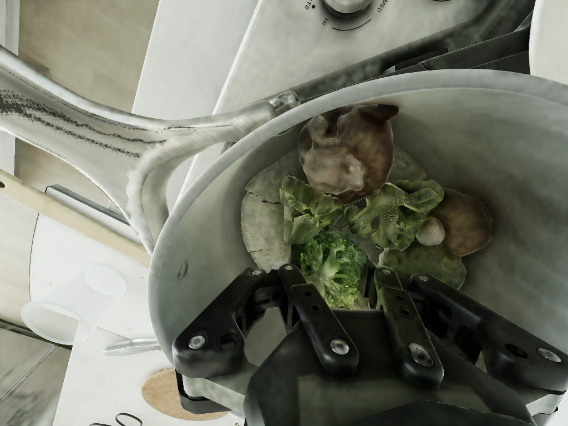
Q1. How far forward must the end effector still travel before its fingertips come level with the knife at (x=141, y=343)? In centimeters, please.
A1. 10.1

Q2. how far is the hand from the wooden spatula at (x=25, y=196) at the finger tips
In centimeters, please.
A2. 31.5

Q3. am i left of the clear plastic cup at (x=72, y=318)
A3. no

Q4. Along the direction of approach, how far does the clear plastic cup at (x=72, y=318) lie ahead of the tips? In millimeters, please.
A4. 55

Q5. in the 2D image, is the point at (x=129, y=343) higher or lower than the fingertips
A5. lower

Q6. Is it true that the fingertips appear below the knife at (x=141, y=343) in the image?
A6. no

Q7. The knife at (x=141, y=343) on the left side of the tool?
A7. yes

